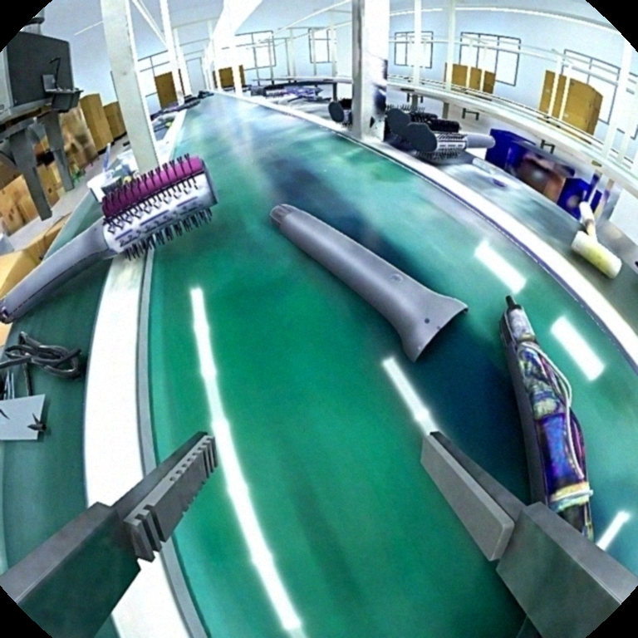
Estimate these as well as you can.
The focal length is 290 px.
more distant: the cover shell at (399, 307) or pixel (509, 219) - pixel (509, 219)
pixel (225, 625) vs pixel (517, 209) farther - pixel (517, 209)
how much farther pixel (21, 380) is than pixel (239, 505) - 4.3 centimeters
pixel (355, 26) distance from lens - 35.3 centimeters
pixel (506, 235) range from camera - 30.4 centimeters
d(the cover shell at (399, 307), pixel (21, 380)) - 38.7 centimeters
